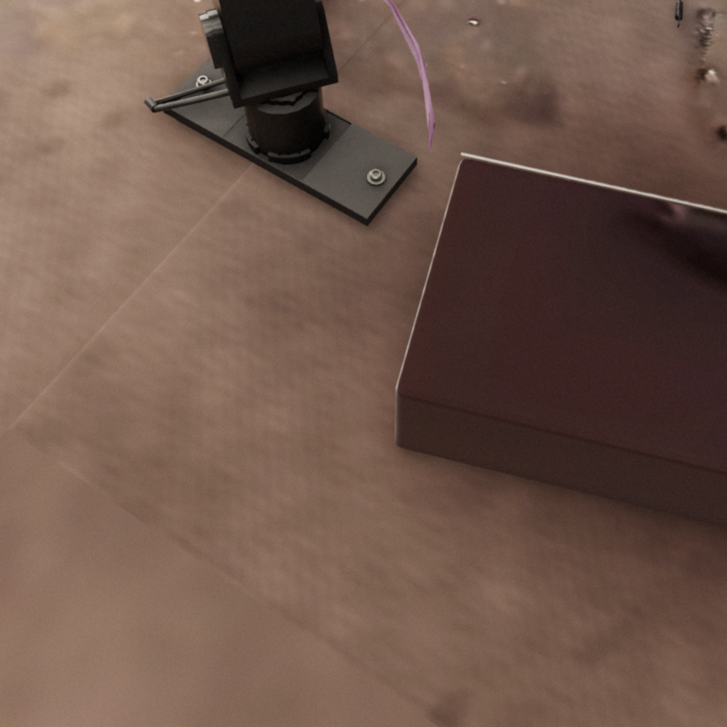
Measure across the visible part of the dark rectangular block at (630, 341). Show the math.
Physical span ≈ 20.7 cm
Edge pixels: (593, 494), (665, 201)
Span in the image = sqrt((665 - 593)^2 + (494 - 201)^2) = 302 px
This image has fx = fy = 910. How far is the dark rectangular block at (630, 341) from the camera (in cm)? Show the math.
Distance from the camera = focal length * physical span / span in the image = 910 * 20.7 / 302 = 62.4 cm
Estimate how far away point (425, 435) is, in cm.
60.5
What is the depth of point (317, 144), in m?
0.746
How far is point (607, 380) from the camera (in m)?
0.568
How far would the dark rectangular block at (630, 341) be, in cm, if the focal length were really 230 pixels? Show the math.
Distance from the camera = focal length * physical span / span in the image = 230 * 20.7 / 302 = 15.8 cm
